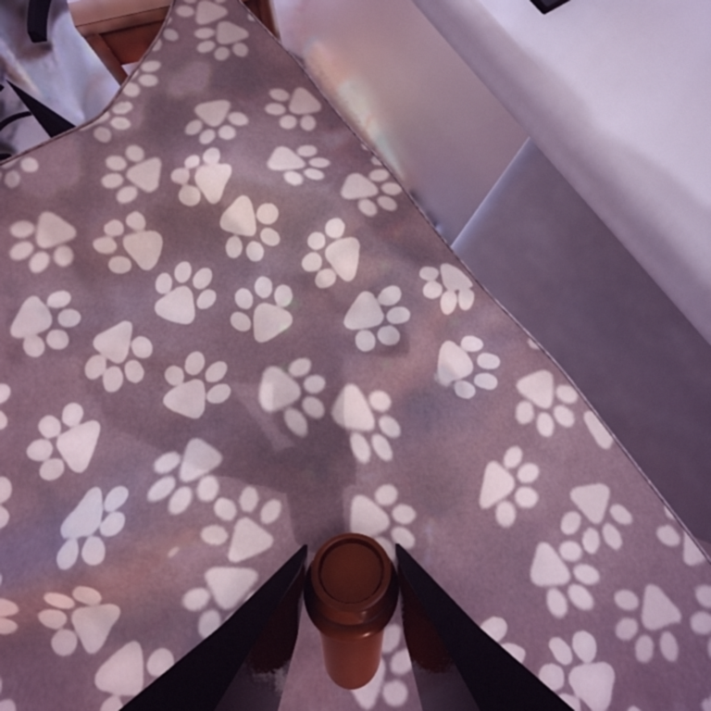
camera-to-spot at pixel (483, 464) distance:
111 mm
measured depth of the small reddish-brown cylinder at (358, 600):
71 mm
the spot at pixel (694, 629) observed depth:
106 mm
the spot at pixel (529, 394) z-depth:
117 mm
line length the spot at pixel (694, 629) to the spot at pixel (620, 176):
207 mm
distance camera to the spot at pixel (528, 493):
112 mm
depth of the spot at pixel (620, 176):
119 mm
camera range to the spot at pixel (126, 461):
108 mm
